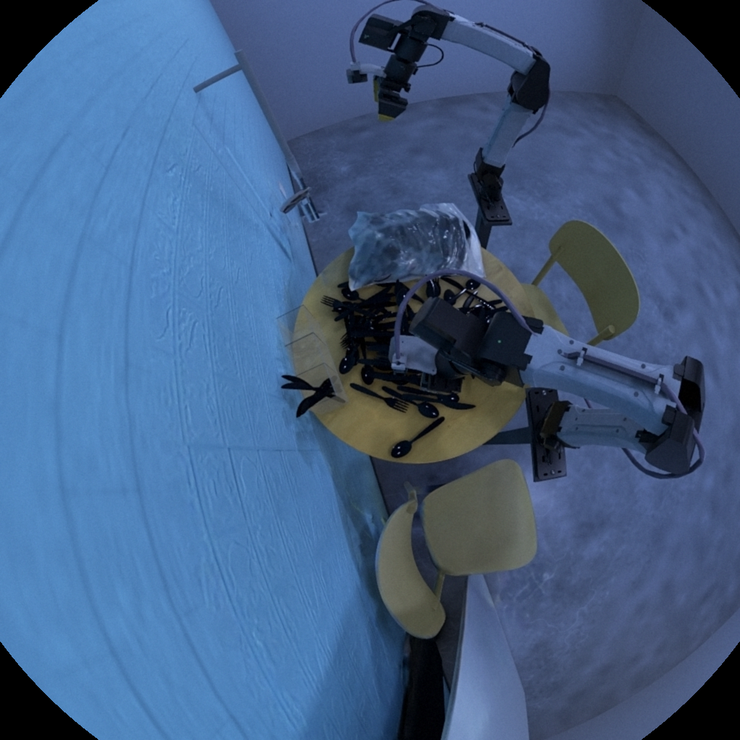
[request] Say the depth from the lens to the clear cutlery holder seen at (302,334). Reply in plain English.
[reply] Estimated at 76.8 cm.
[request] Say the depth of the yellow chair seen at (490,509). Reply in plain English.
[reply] Estimated at 84.1 cm.
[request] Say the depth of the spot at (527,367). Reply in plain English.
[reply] Estimated at 31.1 cm.
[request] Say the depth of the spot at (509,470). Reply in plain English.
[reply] Estimated at 84.8 cm.
